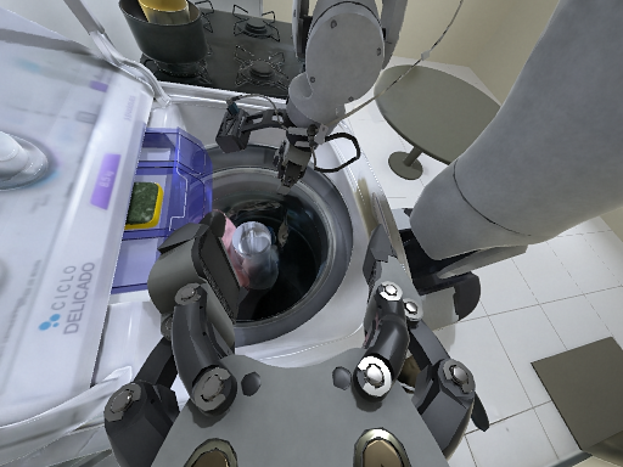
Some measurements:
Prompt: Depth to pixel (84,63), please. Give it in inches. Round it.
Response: The depth is 12 in.

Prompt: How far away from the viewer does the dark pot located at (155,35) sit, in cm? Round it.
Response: Looks like 49 cm.

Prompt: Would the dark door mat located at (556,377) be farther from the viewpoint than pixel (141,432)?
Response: Yes

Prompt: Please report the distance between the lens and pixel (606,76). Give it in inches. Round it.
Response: 8 in.

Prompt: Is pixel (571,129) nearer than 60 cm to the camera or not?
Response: Yes

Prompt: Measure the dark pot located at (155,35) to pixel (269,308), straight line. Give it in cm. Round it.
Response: Estimated: 75 cm.

